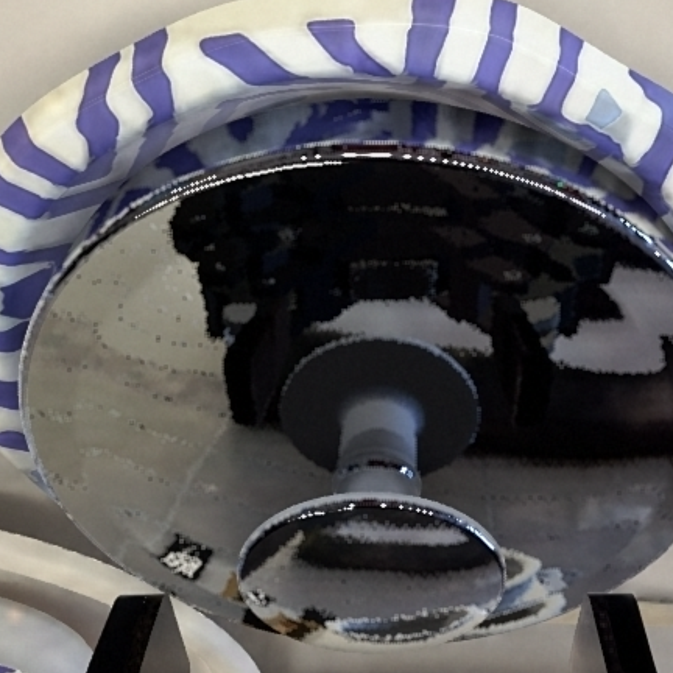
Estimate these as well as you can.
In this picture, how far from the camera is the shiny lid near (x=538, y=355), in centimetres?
About 11.0 centimetres.
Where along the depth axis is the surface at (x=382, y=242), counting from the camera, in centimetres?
It's about 10.0 centimetres away.
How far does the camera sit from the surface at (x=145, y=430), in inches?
5.0 inches from the camera.
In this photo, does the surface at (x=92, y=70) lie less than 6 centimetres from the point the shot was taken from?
No.
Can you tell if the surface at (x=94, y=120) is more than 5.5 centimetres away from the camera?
Yes.
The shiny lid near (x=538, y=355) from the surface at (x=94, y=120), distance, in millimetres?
Around 74 millimetres, point to point.
